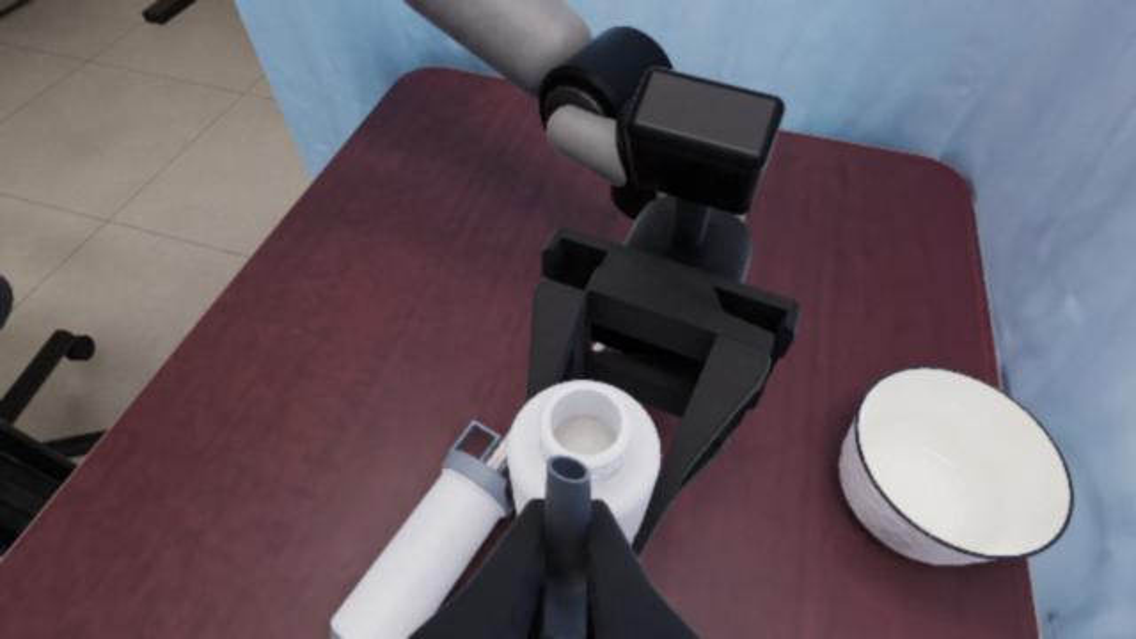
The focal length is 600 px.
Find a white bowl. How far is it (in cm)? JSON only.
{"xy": [918, 455], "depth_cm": 40.6}
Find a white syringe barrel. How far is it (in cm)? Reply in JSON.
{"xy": [410, 599], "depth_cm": 31.4}
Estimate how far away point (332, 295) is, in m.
0.486
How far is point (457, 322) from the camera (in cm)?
47.2
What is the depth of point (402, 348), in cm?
45.6
